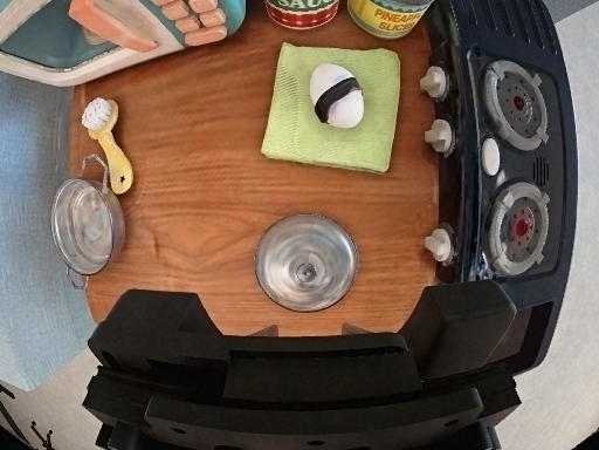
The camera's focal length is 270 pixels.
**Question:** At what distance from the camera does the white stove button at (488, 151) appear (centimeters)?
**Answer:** 17.6

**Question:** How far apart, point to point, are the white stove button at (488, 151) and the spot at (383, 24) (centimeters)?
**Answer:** 13.5

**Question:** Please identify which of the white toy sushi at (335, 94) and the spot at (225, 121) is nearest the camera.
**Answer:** white toy sushi at (335, 94)

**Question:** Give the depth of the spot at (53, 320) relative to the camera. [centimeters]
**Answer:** 31.3

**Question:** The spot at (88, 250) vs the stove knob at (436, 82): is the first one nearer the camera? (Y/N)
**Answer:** N

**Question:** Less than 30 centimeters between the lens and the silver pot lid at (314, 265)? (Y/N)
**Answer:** Y

